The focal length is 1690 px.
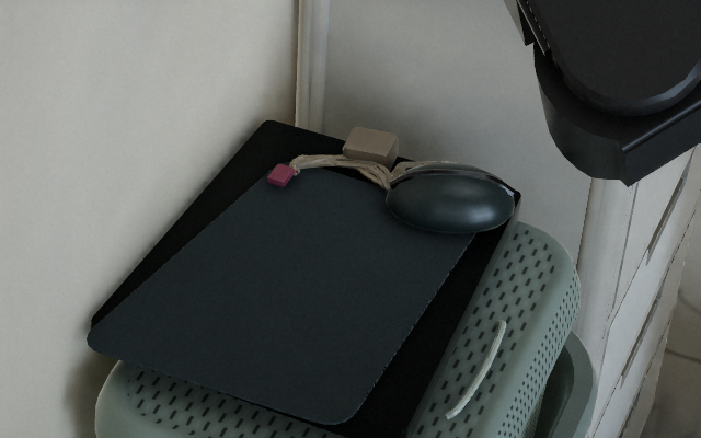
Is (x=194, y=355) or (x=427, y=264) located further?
(x=427, y=264)

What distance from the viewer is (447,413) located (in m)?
1.169

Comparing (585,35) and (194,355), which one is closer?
(585,35)

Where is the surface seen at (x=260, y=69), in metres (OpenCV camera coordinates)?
(-0.073, -0.121, 1.369)

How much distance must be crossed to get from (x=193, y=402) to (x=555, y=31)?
44.2cm

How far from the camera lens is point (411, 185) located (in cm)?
127.9

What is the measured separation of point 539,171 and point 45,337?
0.450 meters

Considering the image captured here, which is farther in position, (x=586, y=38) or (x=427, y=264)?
(x=427, y=264)

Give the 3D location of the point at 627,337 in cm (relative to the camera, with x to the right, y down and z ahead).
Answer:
(26.9, 11.6, 163.9)

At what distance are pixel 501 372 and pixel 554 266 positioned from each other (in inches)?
5.10

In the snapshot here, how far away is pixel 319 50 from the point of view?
4.594 feet

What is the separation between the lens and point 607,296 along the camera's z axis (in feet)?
4.716

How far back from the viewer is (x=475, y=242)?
1.282 metres

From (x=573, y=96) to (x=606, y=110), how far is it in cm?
2.2

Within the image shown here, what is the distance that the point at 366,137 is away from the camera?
4.394 ft

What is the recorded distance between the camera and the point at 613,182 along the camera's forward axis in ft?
4.445

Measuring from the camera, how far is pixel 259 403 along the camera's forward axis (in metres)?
1.136

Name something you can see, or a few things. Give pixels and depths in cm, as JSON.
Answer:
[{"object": "mouse mat", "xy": [301, 323], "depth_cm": 119.8}, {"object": "pink block", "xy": [280, 171], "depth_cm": 132.2}, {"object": "beige charger", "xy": [376, 157], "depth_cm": 132.7}, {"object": "computer mouse", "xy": [457, 193], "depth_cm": 127.1}]
